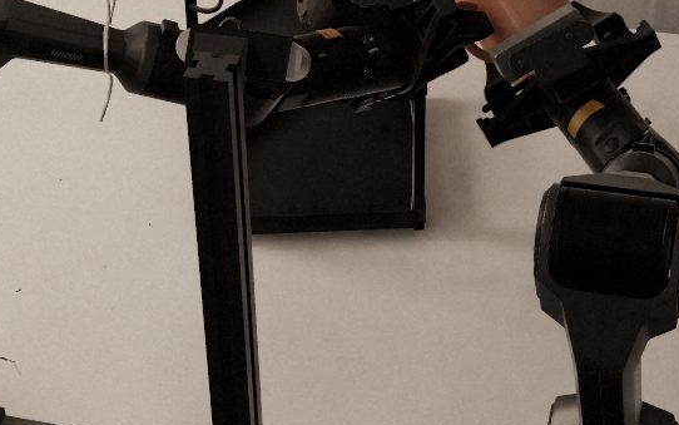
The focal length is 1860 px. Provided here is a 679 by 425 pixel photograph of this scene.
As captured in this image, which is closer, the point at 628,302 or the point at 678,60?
the point at 628,302

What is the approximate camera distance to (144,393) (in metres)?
1.676

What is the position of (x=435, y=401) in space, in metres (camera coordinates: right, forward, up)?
(0.085, 1.661, -0.169)

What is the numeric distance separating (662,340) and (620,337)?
540 millimetres

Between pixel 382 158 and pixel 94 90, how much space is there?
349 millimetres

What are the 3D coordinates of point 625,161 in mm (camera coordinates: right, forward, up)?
(206, 1346, 37)

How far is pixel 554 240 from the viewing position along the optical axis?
3.870 ft

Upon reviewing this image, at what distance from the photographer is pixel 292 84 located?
1.446 meters

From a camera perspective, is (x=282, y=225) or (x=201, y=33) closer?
(x=201, y=33)

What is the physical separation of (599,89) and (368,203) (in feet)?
1.360

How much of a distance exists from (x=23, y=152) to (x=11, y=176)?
0.041 m

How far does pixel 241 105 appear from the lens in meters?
1.226

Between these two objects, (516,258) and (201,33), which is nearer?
(201,33)

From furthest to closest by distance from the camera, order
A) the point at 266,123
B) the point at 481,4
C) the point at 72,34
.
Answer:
1. the point at 266,123
2. the point at 481,4
3. the point at 72,34

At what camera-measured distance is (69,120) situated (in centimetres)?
200.4

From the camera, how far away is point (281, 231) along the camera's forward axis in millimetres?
1840

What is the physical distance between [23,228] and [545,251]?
81.4 centimetres

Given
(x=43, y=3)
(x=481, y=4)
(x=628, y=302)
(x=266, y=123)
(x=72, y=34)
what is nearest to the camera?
(x=628, y=302)

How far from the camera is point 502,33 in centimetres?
158.4

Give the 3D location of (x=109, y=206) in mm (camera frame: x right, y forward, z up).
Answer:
(-234, 1887, 6)

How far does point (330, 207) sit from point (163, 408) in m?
0.305

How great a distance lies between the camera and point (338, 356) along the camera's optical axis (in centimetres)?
170.9

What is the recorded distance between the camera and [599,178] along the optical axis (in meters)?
1.232
